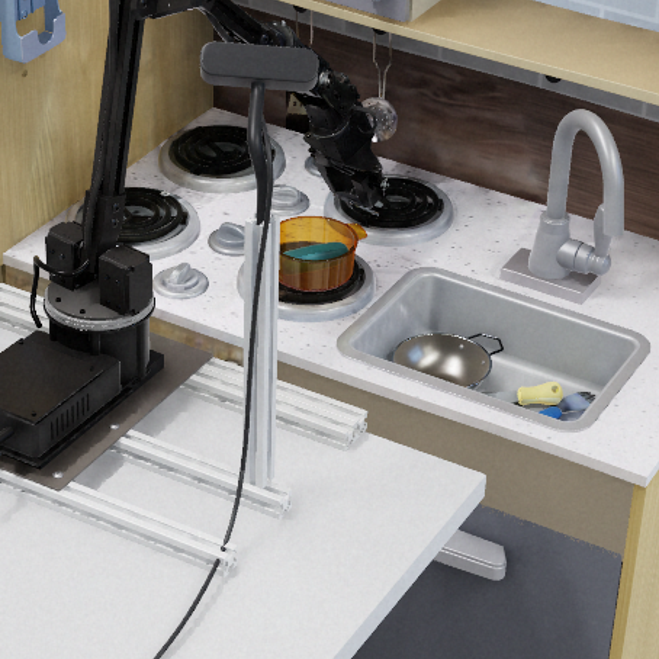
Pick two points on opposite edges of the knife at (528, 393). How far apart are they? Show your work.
True span ≈ 6.4 cm
Endpoints: (496, 393), (562, 393)
Apparent span = 562 - 496 = 66 px
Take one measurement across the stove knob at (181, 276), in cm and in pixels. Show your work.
True span ≈ 3.6 cm
Endpoints: (161, 276), (198, 276)
Apparent span = 198 - 161 = 37 px
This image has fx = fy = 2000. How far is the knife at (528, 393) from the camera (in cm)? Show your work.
Depth = focal length * true span / apparent span = 2000 * 6.4 / 66 = 193.9 cm
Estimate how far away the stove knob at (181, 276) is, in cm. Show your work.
Depth = focal length * true span / apparent span = 2000 * 3.6 / 37 = 194.6 cm
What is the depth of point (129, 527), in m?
1.608
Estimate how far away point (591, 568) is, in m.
1.815
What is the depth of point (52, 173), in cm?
200.7
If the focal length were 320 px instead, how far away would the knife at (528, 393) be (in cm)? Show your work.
Depth = focal length * true span / apparent span = 320 * 6.4 / 66 = 31.0 cm
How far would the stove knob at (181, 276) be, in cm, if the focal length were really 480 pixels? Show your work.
Depth = focal length * true span / apparent span = 480 * 3.6 / 37 = 46.7 cm
